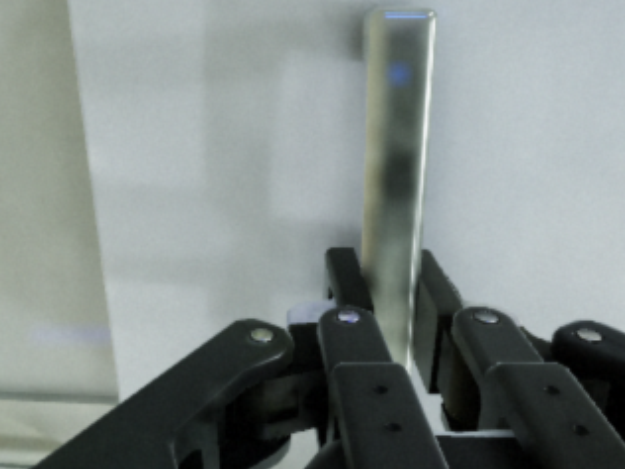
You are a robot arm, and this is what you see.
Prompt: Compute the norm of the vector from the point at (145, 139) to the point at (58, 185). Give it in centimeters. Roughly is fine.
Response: About 24 centimeters.

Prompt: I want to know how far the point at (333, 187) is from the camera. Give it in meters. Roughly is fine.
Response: Maybe 0.17 meters.

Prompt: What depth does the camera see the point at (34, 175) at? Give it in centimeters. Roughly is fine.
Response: The depth is 37 centimeters.

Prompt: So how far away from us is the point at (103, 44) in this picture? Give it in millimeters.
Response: 161 millimeters, roughly.

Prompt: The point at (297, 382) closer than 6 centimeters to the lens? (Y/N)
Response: N.

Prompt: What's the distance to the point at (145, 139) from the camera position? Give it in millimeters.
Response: It's about 170 millimeters away.

